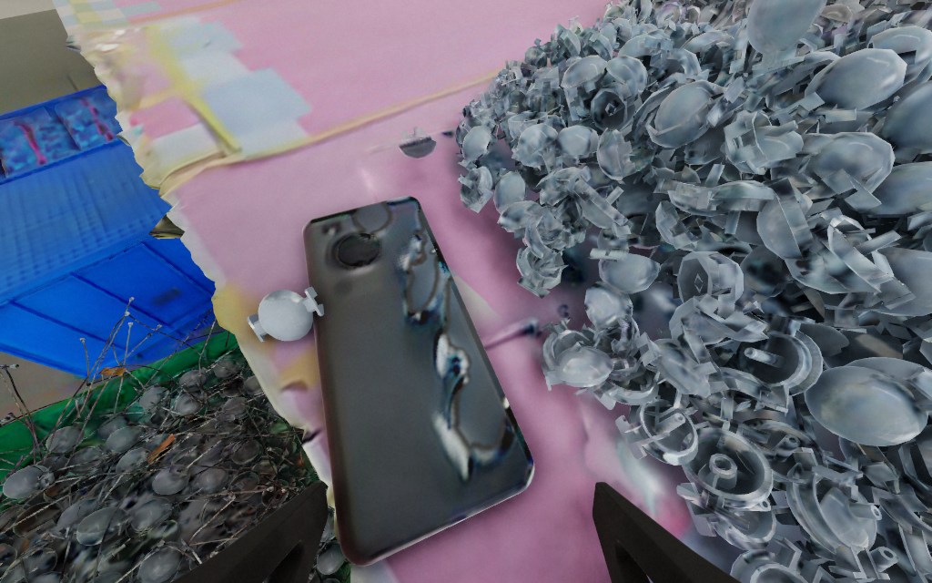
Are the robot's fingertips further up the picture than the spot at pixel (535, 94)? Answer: No.
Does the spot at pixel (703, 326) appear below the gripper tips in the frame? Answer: No.
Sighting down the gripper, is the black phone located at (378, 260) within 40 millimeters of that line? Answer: No.
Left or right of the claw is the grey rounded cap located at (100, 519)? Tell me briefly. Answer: For the grey rounded cap located at (100, 519), it's left.
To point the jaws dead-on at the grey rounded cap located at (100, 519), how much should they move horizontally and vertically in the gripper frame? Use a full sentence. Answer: It's 277 millimeters left and 133 millimeters down in the gripper's frame.
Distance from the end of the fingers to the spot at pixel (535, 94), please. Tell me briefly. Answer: It's 212 millimeters.
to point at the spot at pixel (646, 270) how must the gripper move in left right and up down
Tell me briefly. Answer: The move is 76 millimeters right and 69 millimeters up.
